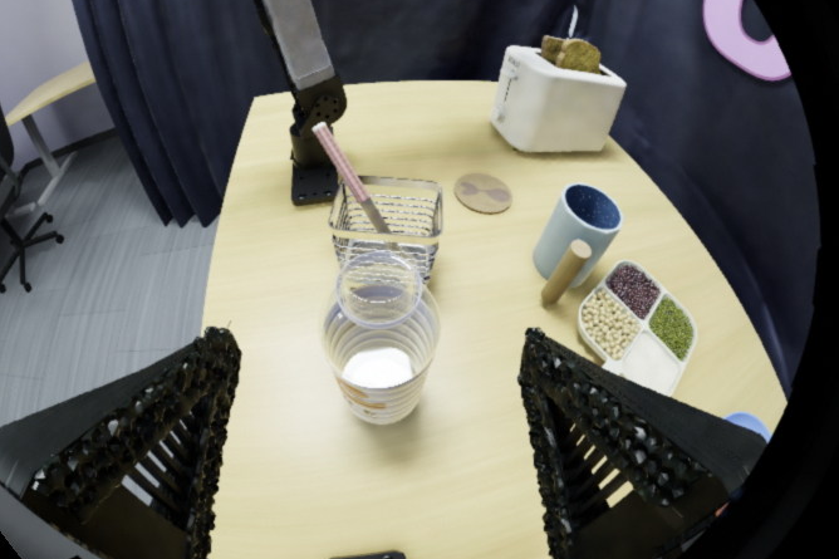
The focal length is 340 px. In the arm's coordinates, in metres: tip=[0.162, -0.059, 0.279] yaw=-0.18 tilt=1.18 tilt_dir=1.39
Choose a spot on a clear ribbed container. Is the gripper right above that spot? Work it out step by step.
Clear ribbed container: pixel (366, 315)
Going straight down, the gripper lands at: (382, 441)
Gap right in the picture ≈ -0.006 m
Gap up in the picture ≈ 0.033 m
Picture right, in the arm's axes = (cos(yaw), sin(yaw)) = (cos(-0.18), sin(-0.18)) = (0.984, -0.179)
Picture up, in the arm's axes = (-sin(yaw), cos(yaw)) = (0.179, 0.984)
Move = gap right × picture right + gap up × picture up = -0.006 × (0.984, -0.179) + 0.033 × (0.179, 0.984) = (0.000, 0.034) m
New position = tip + move = (0.162, -0.059) + (0.000, 0.034) = (0.162, -0.025) m
Distance to move = √(0.000² + 0.034²) = 0.034 m
Lined up (within 0.02 m)? 0.034 ≥ 0.02, so no
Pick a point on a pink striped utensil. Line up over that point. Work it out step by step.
Pink striped utensil: pixel (358, 195)
Going straight down, the gripper lands at: (382, 441)
Gap right in the picture ≈ -0.025 m
Gap up in the picture ≈ 0.219 m
Picture right, in the arm's axes = (cos(yaw), sin(yaw)) = (cos(-0.18), sin(-0.18)) = (0.984, -0.179)
Picture up, in the arm's axes = (-sin(yaw), cos(yaw)) = (0.179, 0.984)
Move = gap right × picture right + gap up × picture up = -0.025 × (0.984, -0.179) + 0.219 × (0.179, 0.984) = (0.015, 0.220) m
New position = tip + move = (0.162, -0.059) + (0.015, 0.220) = (0.177, 0.161) m
Distance to move = √(0.015² + 0.220²) = 0.221 m
Lined up already (within 0.02 m)? 0.221 ≥ 0.02, so no
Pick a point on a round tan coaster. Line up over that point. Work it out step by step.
Round tan coaster: pixel (470, 187)
Going straight down, the gripper lands at: (382, 441)
Gap right in the picture ≈ 0.130 m
Gap up in the picture ≈ 0.345 m
Picture right, in the arm's axes = (cos(yaw), sin(yaw)) = (cos(-0.18), sin(-0.18)) = (0.984, -0.179)
Picture up, in the arm's axes = (-sin(yaw), cos(yaw)) = (0.179, 0.984)
Move = gap right × picture right + gap up × picture up = 0.130 × (0.984, -0.179) + 0.345 × (0.179, 0.984) = (0.190, 0.316) m
New position = tip + move = (0.162, -0.059) + (0.190, 0.316) = (0.352, 0.257) m
Distance to move = √(0.190² + 0.316²) = 0.369 m
Lined up already (within 0.02 m)? 0.369 ≥ 0.02, so no
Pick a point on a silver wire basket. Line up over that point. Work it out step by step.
Silver wire basket: pixel (421, 248)
Going straight down, the gripper lands at: (382, 441)
Gap right in the picture ≈ 0.048 m
Gap up in the picture ≈ 0.227 m
Picture right, in the arm's axes = (cos(yaw), sin(yaw)) = (cos(-0.18), sin(-0.18)) = (0.984, -0.179)
Picture up, in the arm's axes = (-sin(yaw), cos(yaw)) = (0.179, 0.984)
Move = gap right × picture right + gap up × picture up = 0.048 × (0.984, -0.179) + 0.227 × (0.179, 0.984) = (0.088, 0.215) m
New position = tip + move = (0.162, -0.059) + (0.088, 0.215) = (0.250, 0.156) m
Distance to move = √(0.088² + 0.215²) = 0.232 m
Lined up already (within 0.02 m)? 0.232 ≥ 0.02, so no
